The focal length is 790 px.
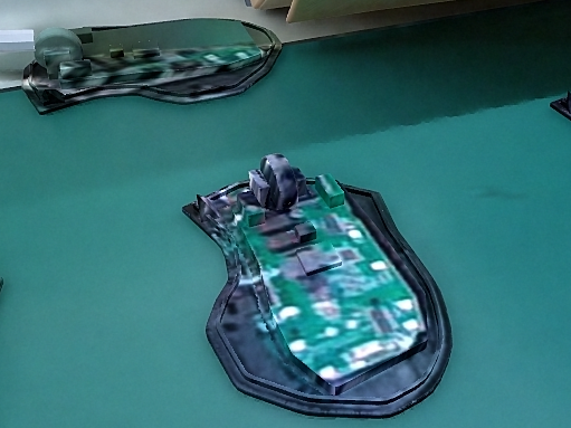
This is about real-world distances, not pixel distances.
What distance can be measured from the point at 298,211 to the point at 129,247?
60 mm

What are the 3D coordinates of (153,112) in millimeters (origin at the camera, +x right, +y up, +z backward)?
(-55, 43, -339)

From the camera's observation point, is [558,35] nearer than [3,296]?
No

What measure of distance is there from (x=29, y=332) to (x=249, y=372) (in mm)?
70

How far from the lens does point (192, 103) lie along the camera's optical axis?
34.2cm

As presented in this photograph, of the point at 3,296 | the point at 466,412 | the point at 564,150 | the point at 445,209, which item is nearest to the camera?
the point at 466,412

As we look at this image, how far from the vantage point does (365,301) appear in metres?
0.25

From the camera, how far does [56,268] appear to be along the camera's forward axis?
27.1cm

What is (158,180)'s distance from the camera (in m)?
0.30

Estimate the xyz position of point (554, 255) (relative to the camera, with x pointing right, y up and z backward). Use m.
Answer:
(0.095, -0.015, -0.270)

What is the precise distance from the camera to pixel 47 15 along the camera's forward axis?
400mm

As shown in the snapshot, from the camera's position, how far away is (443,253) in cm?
27.2

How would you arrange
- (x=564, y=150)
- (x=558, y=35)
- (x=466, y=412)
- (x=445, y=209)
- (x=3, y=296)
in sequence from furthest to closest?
(x=558, y=35)
(x=564, y=150)
(x=445, y=209)
(x=3, y=296)
(x=466, y=412)

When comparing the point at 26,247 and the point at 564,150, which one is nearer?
the point at 26,247

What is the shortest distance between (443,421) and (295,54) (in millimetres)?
209

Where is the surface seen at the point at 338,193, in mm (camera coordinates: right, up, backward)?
(19, 7, -279)

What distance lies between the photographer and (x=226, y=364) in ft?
0.77

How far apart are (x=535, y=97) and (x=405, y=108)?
6.1cm

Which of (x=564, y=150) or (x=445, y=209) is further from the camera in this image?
(x=564, y=150)

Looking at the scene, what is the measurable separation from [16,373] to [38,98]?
0.470ft

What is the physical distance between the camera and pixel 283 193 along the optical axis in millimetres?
275

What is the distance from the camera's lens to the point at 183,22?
1.265 ft

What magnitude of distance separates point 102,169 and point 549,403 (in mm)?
185
